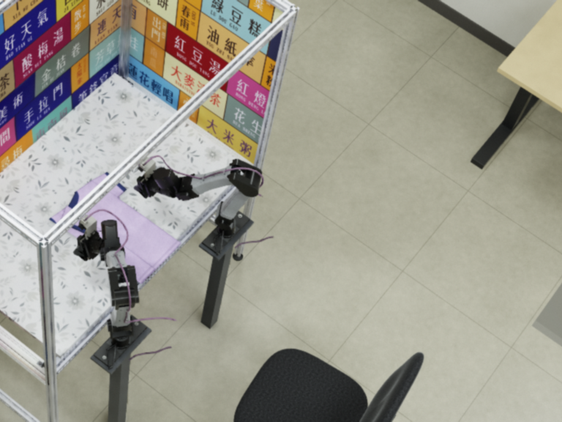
what depth is pixel <24, 380> at
Answer:
481 centimeters
Tell me how far it is between pixel <137, 114> and pixel <130, 289>.
Answer:
111 centimeters
Length of the straight line joining pixel <410, 418> and pixel <29, 386>?
Answer:
163 centimeters
Please report the distance between the lens and pixel <410, 418>.
Answer:
497 centimeters
Estimate the real-world distance between pixel <34, 66> and pixel <24, 380>.
Answer:
140 centimeters
what depth is pixel <29, 386> at
Answer:
480 centimeters
